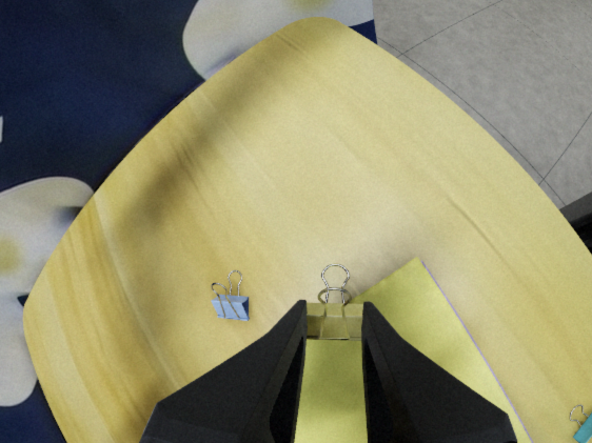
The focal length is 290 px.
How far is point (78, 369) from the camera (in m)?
0.197
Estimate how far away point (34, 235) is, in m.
0.212
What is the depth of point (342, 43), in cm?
24.0
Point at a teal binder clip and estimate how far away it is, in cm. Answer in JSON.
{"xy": [585, 429], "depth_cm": 12.2}
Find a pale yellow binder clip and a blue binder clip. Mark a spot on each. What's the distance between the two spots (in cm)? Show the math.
Pale yellow binder clip: pixel (339, 325), depth ≈ 11.4 cm
Blue binder clip: pixel (232, 305), depth ≈ 18.0 cm
Offset in the image plane ≈ 7.3 cm
Depth offset = 18.0 - 11.4 = 6.6 cm
Straight-line distance = sqrt(offset in the image plane^2 + depth offset^2) = sqrt(7.3^2 + 6.6^2) = 9.8 cm
